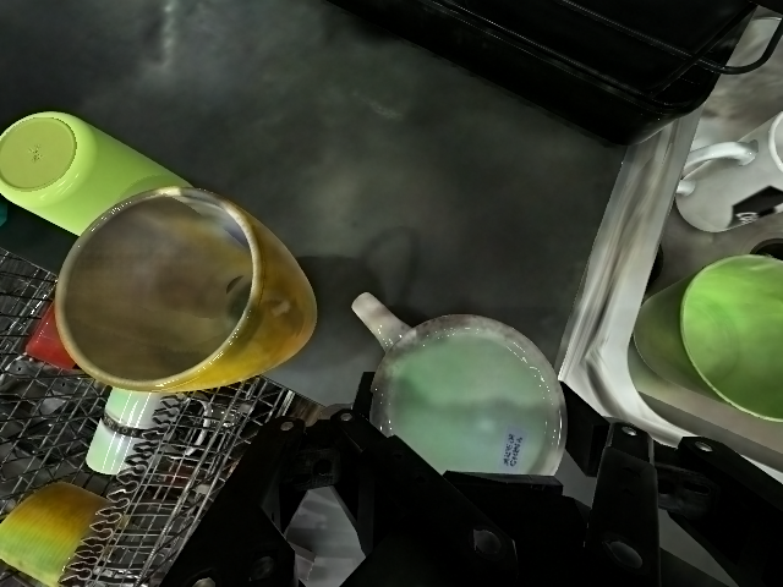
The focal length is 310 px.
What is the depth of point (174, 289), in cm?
17.9
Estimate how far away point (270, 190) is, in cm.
25.2
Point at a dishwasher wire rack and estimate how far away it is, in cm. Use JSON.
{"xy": [63, 382], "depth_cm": 51.6}
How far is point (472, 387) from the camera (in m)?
0.130
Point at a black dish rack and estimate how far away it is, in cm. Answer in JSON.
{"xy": [469, 49], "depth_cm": 24.3}
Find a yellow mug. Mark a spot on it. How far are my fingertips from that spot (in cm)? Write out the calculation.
Where the fingertips would meet: pixel (455, 384), depth ≈ 16.1 cm
Yellow mug: pixel (213, 319), depth ≈ 20.9 cm
Forward = object depth − fingertip depth = 20.9 − 16.1 = 4.8 cm
Right of the fingertips ≈ -15.3 cm
Down from the fingertips ≈ -2.9 cm
Straight-line distance = √(forward² + right² + down²) = √(4.8² + (-15.3)² + (-2.9)²) = 16.3 cm
